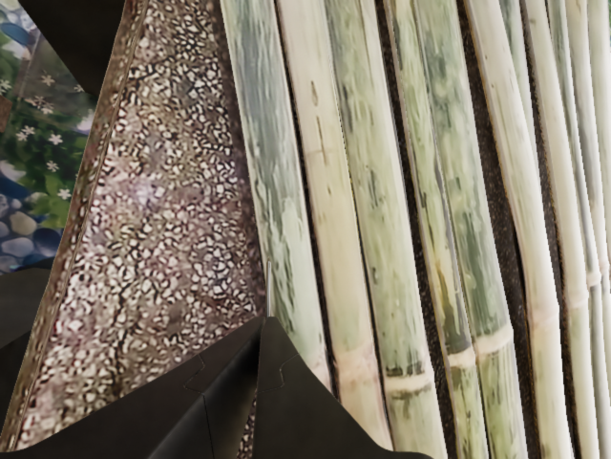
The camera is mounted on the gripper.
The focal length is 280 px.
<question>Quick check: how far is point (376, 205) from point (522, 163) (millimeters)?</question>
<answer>~126 millimetres</answer>
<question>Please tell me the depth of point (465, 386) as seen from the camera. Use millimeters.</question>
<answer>~189 millimetres</answer>
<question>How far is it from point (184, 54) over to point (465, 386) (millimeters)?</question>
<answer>~262 millimetres</answer>
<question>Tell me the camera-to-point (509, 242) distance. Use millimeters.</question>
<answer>~263 millimetres</answer>
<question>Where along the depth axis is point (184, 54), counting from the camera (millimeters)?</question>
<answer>~150 millimetres</answer>
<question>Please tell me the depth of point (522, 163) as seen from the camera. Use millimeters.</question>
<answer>~203 millimetres</answer>
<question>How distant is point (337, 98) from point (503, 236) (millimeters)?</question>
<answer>~209 millimetres</answer>
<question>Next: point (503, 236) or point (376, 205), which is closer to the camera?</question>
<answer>point (376, 205)</answer>
